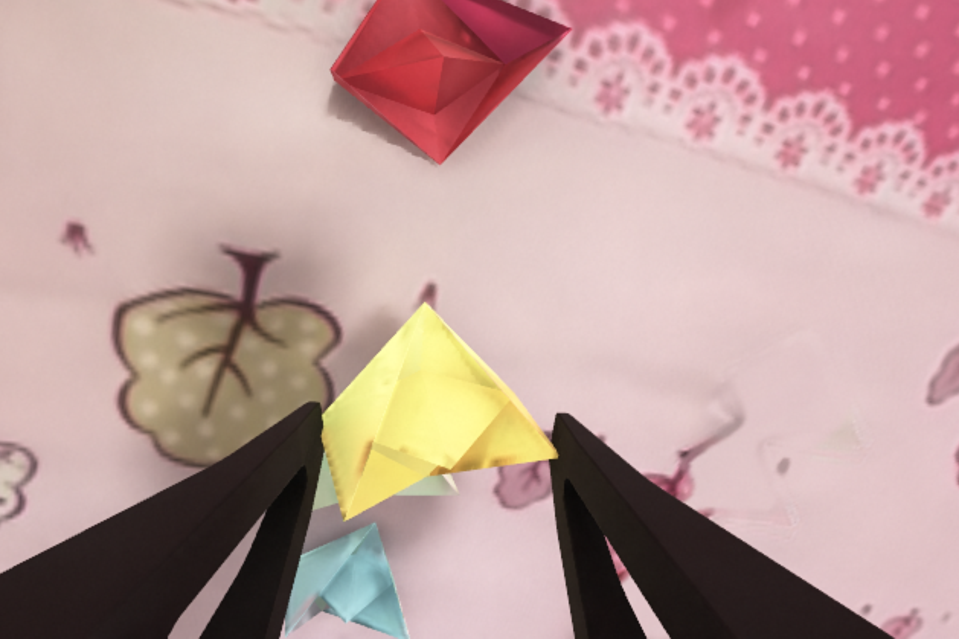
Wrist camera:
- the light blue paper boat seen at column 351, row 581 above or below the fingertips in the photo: Below
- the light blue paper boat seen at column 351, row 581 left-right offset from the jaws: Left by 3.7 centimetres
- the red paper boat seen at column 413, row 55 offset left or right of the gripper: Left by 0.8 centimetres
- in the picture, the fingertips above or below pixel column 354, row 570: Above
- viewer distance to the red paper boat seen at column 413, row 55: 12.6 centimetres
